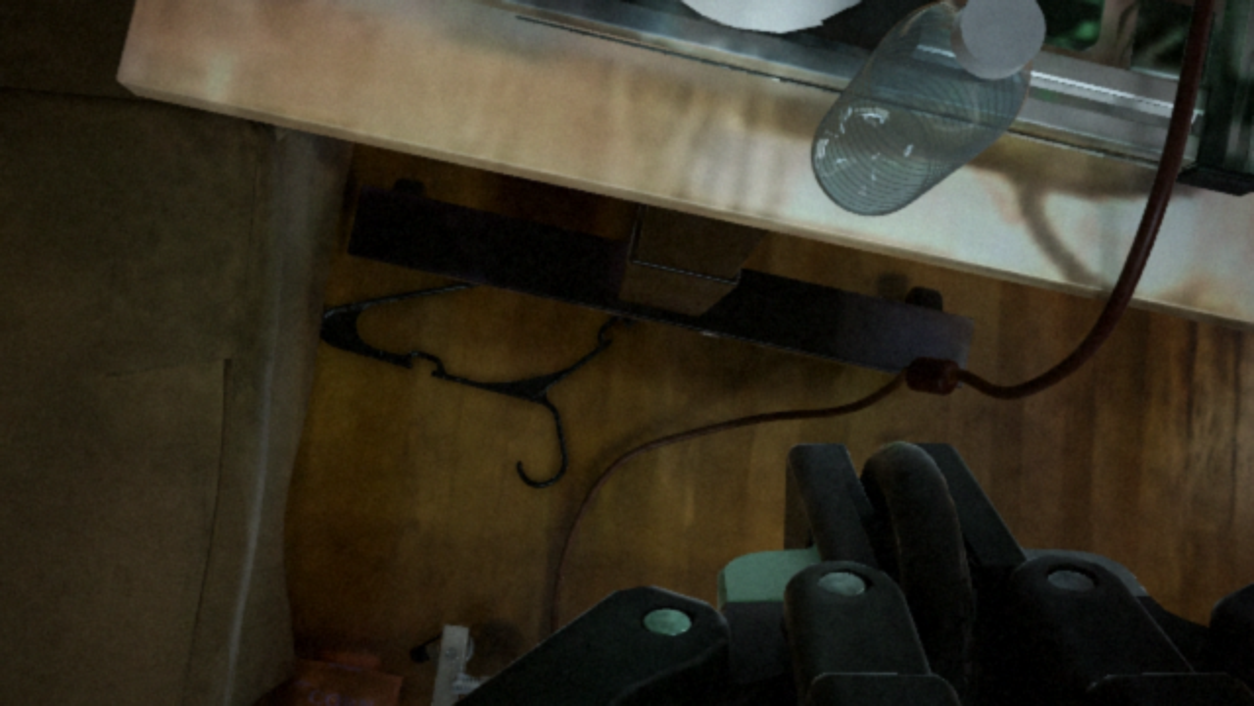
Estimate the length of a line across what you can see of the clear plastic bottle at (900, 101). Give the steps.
Actual span ≈ 5.8 cm
Endpoints: (861, 66), (967, 162)
Span in the image = √((967 - 861)² + (162 - 66)²) = 143 px
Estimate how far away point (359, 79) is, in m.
0.62
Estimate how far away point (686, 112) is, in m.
0.63
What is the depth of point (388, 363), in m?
1.34
